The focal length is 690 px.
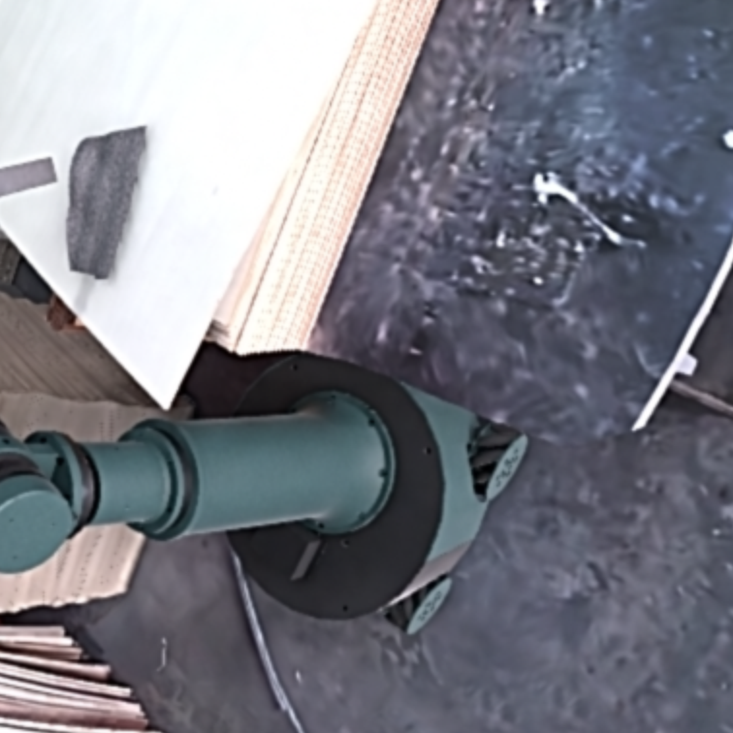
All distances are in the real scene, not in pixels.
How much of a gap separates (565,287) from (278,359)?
1228 millimetres

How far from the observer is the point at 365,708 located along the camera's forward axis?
4.691 feet

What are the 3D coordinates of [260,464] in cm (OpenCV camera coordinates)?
(-14.0, 13.3, 91.6)

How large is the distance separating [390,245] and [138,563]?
1612mm

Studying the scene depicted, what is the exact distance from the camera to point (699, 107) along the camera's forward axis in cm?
36.9

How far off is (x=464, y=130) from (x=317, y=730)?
57.96 inches

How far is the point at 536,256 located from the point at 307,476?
0.647 metres

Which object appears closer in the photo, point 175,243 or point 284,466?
point 175,243

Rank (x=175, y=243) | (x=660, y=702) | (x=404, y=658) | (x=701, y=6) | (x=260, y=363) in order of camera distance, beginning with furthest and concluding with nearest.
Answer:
(x=260, y=363) > (x=404, y=658) > (x=660, y=702) > (x=175, y=243) > (x=701, y=6)

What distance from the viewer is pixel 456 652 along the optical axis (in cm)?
133.4

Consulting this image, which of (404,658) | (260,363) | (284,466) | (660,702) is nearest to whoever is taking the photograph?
(284,466)

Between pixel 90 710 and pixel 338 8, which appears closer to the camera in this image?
pixel 338 8

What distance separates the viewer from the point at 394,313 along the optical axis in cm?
47.3

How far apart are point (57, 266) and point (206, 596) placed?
1323mm

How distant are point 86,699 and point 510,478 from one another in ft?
4.412

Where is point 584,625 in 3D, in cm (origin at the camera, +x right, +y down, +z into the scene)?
(40.9, 49.9, 120.9)

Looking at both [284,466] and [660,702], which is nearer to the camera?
[284,466]

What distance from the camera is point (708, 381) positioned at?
1120 millimetres

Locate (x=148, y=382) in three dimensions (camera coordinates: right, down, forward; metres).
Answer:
(-0.155, 0.014, 0.476)

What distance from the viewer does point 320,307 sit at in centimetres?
50.4

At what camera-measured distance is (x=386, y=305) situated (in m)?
0.476

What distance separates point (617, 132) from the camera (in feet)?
1.300

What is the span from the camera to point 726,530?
1.090 meters
